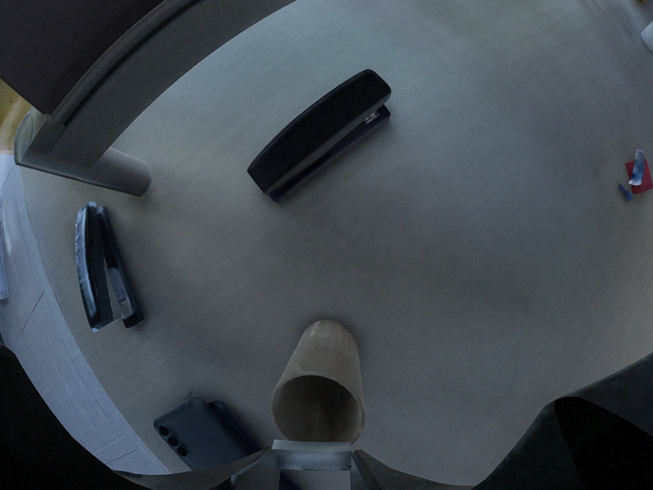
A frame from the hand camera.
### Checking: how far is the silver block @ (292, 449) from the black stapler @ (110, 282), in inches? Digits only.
9.2

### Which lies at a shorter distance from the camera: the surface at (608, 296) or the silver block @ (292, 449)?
silver block @ (292, 449)

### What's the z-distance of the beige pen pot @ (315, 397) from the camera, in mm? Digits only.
185

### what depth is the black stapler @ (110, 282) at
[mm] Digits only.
219

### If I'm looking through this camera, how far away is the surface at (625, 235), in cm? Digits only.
21.3

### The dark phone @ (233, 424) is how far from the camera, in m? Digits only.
0.224

